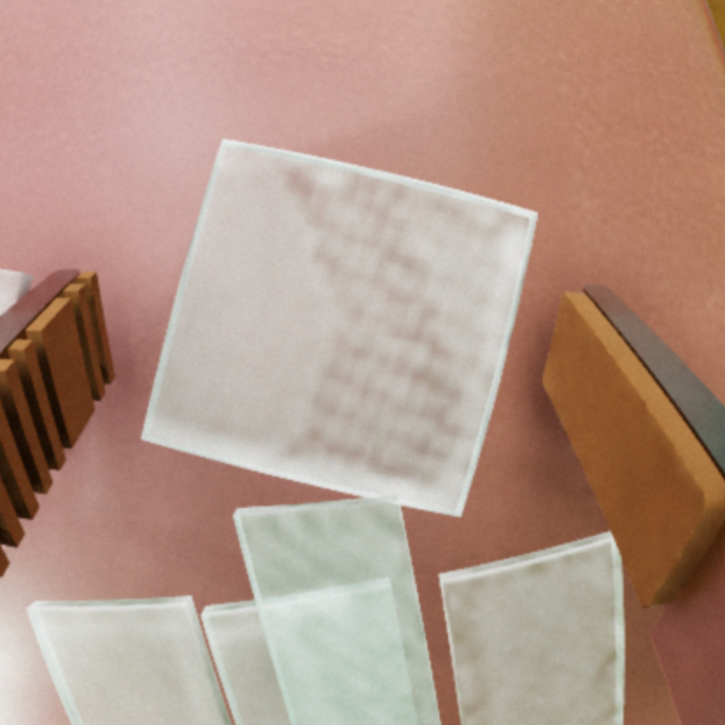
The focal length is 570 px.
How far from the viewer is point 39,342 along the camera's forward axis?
53mm

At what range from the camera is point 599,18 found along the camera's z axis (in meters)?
0.087

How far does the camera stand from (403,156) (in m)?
0.086

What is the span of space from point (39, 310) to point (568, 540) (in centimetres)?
8.6

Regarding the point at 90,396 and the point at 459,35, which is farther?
the point at 459,35

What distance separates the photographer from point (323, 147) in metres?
0.086

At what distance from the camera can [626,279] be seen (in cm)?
8.8

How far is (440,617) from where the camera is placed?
0.290ft

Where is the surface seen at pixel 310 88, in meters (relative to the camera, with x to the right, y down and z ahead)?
(-0.008, -0.045, 0.085)

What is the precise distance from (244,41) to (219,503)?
0.077 meters

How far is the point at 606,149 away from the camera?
0.288 ft

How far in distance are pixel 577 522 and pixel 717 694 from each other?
5.5cm

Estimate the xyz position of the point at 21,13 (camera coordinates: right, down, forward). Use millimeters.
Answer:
(-66, -69, 82)

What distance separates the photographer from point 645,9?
88 millimetres

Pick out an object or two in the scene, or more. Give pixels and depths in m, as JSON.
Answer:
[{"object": "long clear plate", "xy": [510, 659], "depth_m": 0.084}, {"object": "clear square", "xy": [370, 396], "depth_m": 0.082}]

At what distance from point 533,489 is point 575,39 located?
0.260 ft

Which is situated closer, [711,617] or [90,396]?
[711,617]

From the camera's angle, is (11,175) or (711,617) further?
(11,175)
